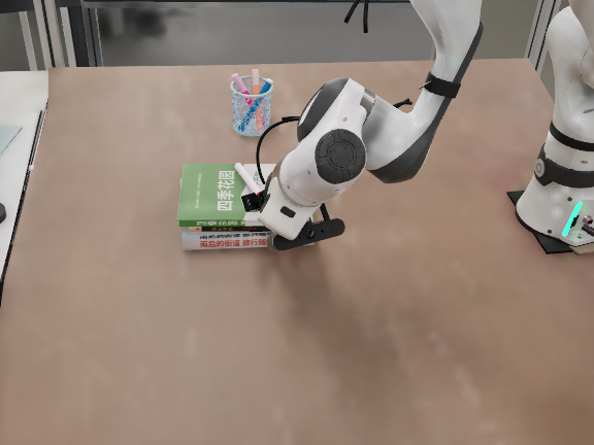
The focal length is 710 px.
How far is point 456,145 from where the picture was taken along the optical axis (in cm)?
157.2

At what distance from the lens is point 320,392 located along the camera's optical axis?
1.030m

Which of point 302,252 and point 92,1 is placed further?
point 92,1

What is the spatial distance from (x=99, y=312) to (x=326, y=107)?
19.36 inches

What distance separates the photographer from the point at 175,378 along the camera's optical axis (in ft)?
3.400

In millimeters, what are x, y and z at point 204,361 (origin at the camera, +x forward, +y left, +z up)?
(1064, 138, -207)

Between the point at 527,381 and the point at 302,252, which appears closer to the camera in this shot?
the point at 527,381

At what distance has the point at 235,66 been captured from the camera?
1.810 metres

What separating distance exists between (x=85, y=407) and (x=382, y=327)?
0.464 m

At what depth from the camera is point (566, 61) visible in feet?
3.897

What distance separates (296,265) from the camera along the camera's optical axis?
1.240 metres

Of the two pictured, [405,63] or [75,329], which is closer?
[75,329]

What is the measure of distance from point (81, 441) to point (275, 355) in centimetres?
29.9

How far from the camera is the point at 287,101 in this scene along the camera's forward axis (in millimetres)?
1685

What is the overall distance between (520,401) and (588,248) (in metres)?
0.402

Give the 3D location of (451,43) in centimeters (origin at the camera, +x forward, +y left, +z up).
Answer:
(93.7, -20.3, 23.6)

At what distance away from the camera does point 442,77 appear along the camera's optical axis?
96.2cm
